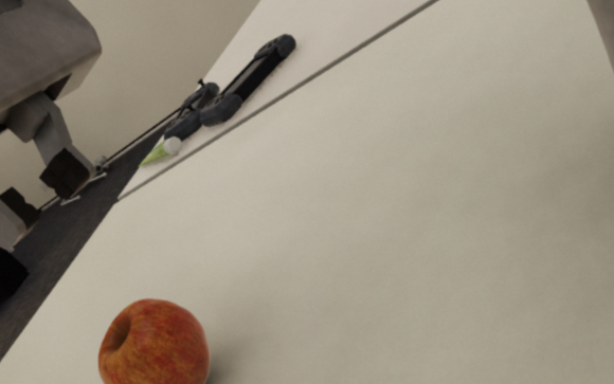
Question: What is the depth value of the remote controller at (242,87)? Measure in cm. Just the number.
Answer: 96.1

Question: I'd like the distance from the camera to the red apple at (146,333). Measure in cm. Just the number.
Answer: 36.2

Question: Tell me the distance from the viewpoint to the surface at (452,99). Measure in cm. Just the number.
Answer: 50.8

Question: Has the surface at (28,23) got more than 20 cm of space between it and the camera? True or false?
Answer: true

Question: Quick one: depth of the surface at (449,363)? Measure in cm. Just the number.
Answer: 29.0

